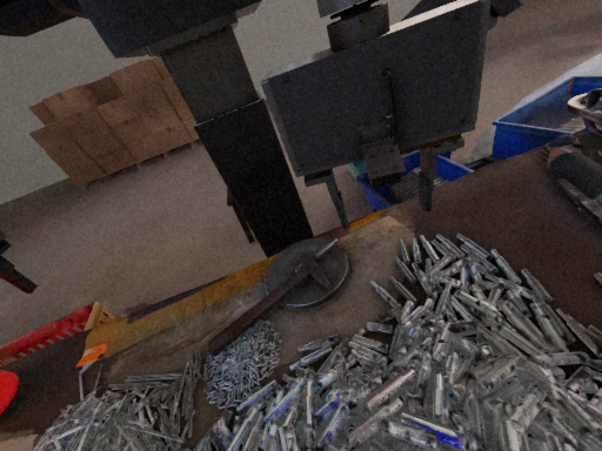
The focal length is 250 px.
Q: What's the straight distance from the surface at (483, 172) over to the surface at (44, 419) (millimetres)?
A: I'd say 746 mm.
Q: Which one is more distant from the lens: the surface at (44, 419) or the surface at (573, 433)?
A: The surface at (44, 419) sits farther back.
Q: The surface at (165, 344) vs the surface at (145, 273): is the first one farther from the camera?
A: Nope
Q: From the camera, how far is the surface at (483, 172) (millimetres)?
A: About 435 mm.
